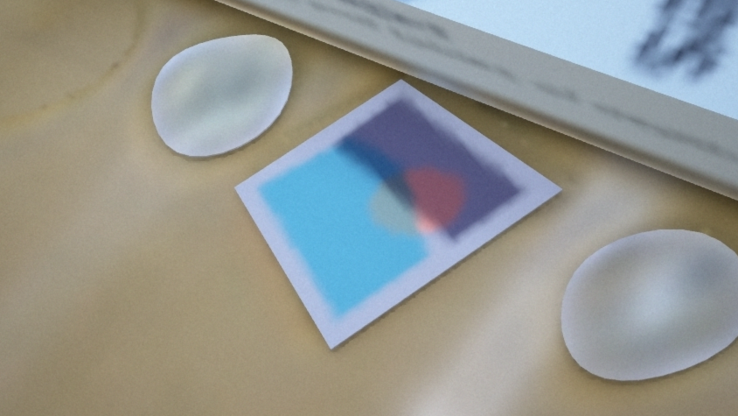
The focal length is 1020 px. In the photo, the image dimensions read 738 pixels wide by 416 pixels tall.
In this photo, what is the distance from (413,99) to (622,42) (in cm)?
6.5

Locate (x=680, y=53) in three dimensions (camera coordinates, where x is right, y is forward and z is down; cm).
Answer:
(6.8, 22.2, -3.4)

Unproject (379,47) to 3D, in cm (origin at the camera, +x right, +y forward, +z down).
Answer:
(0.3, 27.2, -4.3)

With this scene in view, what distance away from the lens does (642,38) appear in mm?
226

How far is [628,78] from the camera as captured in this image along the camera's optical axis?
0.222 metres

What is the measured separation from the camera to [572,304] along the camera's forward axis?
240mm

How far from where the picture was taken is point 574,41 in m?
0.229

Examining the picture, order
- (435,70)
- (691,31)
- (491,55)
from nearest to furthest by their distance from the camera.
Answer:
(691,31) → (491,55) → (435,70)

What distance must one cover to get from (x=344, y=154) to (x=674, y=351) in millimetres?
98

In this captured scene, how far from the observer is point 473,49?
24.6 centimetres

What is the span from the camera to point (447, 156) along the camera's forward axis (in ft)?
0.866

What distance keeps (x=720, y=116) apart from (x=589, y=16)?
3.8cm

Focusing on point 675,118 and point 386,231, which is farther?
point 386,231

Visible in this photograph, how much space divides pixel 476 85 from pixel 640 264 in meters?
0.062

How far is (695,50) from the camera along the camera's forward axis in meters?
0.222

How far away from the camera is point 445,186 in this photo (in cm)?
26.0

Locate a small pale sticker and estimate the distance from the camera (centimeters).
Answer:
[233, 89], 28.7 centimeters

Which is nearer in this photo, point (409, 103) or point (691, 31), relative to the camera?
point (691, 31)
